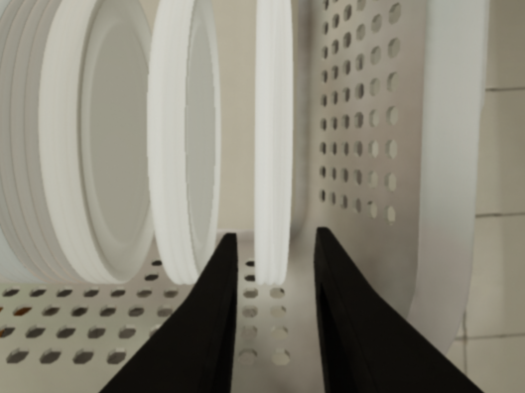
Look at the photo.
required lateral move for the spot at pixel (387, 62) ... right
the spot at pixel (221, 153) left-right offset relative to the gripper ... 3 cm left
TCP to the spot at pixel (387, 62) along tool axis ... 6 cm
